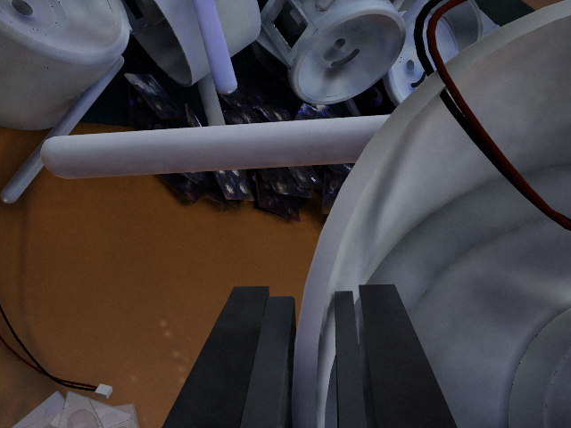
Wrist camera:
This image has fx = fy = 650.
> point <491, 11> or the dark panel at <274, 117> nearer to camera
The dark panel at <274, 117>
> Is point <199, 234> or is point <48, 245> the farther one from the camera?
Point <199, 234>
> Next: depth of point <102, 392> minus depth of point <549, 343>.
16.0 cm
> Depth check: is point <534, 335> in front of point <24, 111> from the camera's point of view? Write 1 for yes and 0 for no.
1
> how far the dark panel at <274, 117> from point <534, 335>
38.6 cm
